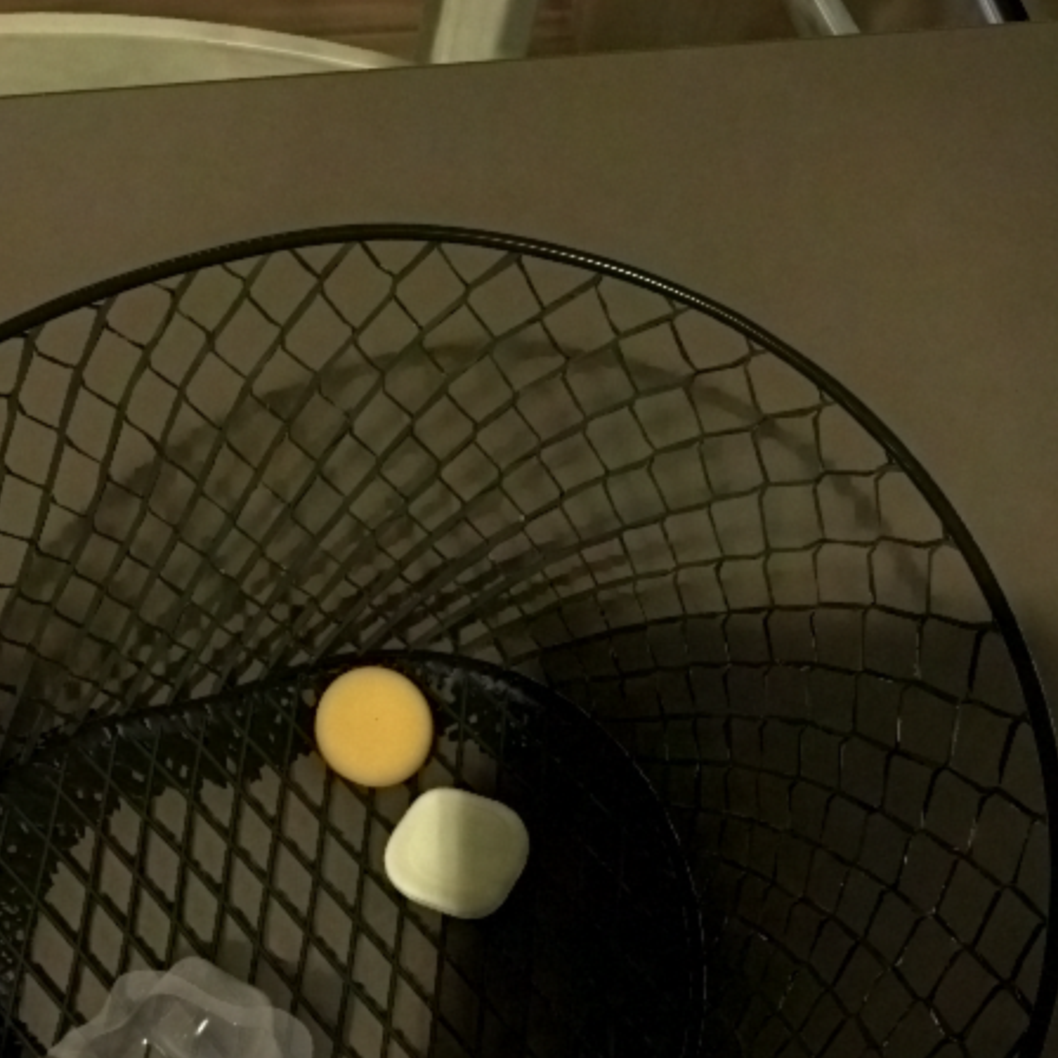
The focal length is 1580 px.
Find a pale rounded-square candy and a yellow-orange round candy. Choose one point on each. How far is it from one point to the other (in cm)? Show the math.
Pale rounded-square candy: at (461, 832), depth ~ 30.3 cm
Yellow-orange round candy: at (360, 707), depth ~ 31.5 cm
Difference in the image plane ~ 3.0 cm
Depth difference = 31.5 - 30.3 = 1.2 cm
Total distance = sqrt(difference in the image plane**2 + depth difference**2) = sqrt(3.0**2 + 1.2**2) = 3.2 cm
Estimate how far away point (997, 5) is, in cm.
75.7
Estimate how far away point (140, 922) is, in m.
0.30
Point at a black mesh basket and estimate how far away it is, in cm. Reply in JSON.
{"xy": [38, 785], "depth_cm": 31.2}
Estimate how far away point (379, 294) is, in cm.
37.0
